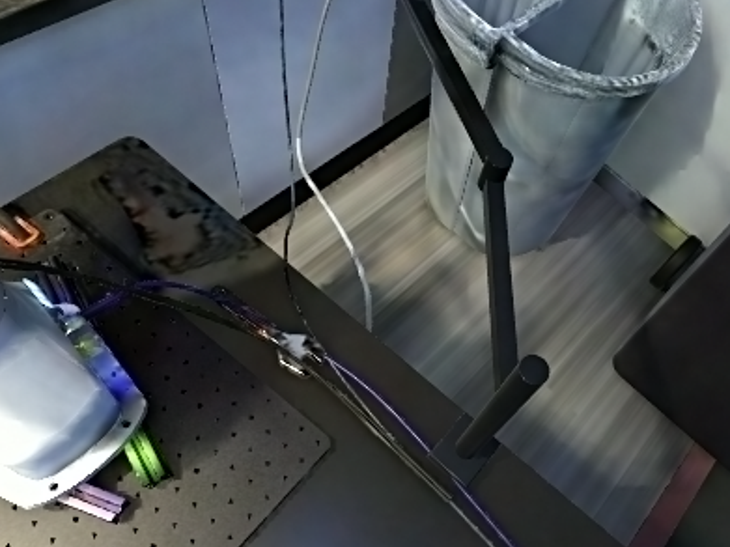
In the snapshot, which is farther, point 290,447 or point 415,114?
point 415,114

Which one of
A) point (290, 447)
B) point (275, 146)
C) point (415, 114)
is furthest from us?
point (415, 114)

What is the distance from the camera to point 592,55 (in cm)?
158.8

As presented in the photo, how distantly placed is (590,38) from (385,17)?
0.51 meters

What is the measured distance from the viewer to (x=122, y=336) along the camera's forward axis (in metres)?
0.81

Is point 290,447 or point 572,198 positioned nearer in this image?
point 290,447

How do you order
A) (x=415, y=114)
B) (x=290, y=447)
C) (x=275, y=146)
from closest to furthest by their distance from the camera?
(x=290, y=447)
(x=275, y=146)
(x=415, y=114)

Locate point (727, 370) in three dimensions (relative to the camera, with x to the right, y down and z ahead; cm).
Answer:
(81.8, 22.1, 130.6)

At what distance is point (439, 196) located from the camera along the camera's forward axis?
68.96 inches

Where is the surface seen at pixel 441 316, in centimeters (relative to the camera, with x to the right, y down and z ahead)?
(21.5, 11.6, 171.4)

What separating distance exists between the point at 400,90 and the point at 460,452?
1.25 m

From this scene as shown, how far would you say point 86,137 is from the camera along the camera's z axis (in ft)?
3.80

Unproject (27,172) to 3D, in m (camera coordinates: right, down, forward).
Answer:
(-0.501, -0.155, 1.131)

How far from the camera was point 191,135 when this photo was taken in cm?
132.6

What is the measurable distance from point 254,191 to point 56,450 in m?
1.01

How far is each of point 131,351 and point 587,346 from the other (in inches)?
49.48

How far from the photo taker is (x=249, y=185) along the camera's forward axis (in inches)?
62.34

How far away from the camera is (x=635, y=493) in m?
1.51

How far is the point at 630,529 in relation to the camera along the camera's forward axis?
4.818ft

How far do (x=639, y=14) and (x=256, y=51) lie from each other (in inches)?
34.56

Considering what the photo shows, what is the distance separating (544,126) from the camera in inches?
50.04

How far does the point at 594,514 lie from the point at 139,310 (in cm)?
118.4
